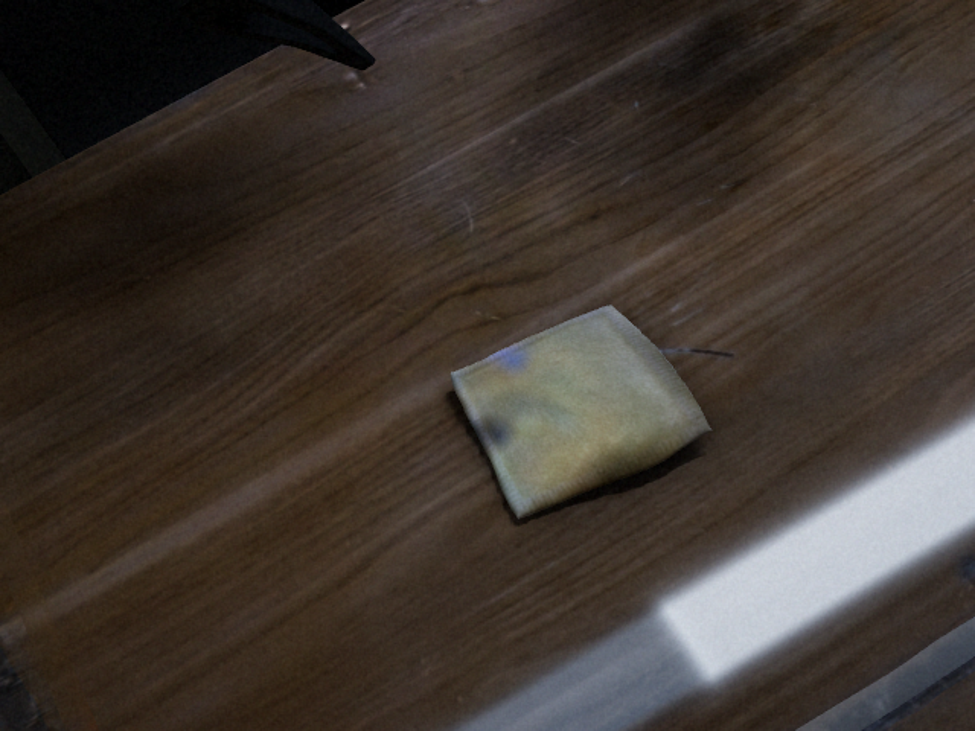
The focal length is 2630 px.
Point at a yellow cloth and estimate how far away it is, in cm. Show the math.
Position in the image: (623, 416)
Endpoints: (485, 450), (671, 364)
Apparent span = sqrt((671 - 485)^2 + (450 - 364)^2) = 205 px
Real span: about 10.0 cm
Depth = focal length * real span / apparent span = 2630 * 10.0 / 205 = 128.3 cm
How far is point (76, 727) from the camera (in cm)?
123.4
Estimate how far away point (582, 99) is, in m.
1.381
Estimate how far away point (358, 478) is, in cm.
128.6
